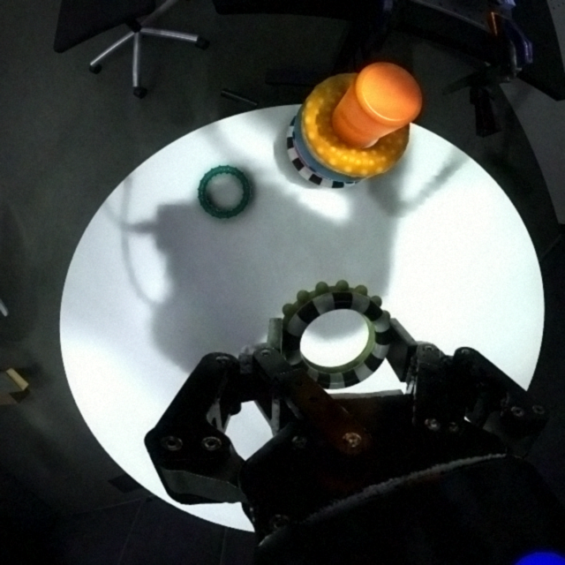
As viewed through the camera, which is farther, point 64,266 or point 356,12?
point 64,266

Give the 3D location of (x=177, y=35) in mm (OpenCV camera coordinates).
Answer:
(-495, -1157, 934)

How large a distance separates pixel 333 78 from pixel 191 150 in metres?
0.192

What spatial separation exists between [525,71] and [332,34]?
1.198 metres

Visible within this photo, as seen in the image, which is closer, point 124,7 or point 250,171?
point 250,171

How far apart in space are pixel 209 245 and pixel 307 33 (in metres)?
1.382

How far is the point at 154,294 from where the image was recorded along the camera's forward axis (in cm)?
35.3

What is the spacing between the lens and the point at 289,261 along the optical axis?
0.342 metres

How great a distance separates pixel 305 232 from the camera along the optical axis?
0.332 m

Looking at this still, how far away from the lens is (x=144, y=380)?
394mm

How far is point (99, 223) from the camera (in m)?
0.324

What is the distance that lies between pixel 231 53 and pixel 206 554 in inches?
107.97

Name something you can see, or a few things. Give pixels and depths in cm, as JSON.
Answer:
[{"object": "striped ring", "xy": [361, 305], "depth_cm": 14.0}, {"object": "dark green ring", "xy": [201, 186], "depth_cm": 30.4}, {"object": "yellow ring", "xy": [316, 138], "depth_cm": 19.0}, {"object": "orange rod", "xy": [365, 103], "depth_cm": 12.4}]

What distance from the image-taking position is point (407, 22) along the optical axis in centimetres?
24.1

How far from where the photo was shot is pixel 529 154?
117.2 cm

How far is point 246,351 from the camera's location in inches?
5.08

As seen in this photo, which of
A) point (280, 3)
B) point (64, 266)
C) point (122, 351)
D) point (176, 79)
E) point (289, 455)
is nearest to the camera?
point (289, 455)

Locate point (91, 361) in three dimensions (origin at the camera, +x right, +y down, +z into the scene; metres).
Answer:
(-0.312, 0.129, 0.386)
